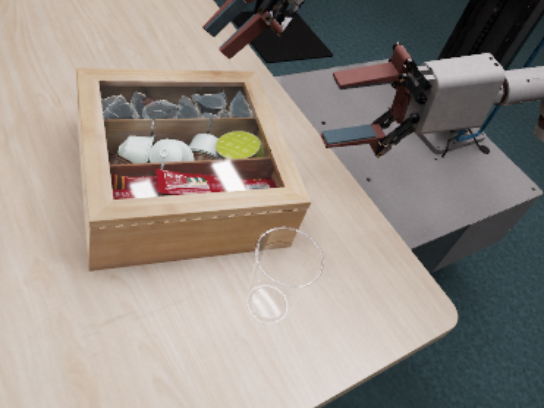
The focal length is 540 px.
Range to the light wooden tea box near (160, 190) in inches? A rough figure will do. ~22 inches
Quick one: is the clear plastic cup near (285, 247) under 4 inches wide? True or false? True
Depth of the clear plastic cup near (285, 247) from the viewer in inches? A rough figure will do. ~22 inches
From end to end, how long is the clear plastic cup near (285, 247) in inches? A rough figure will do. ~4 inches
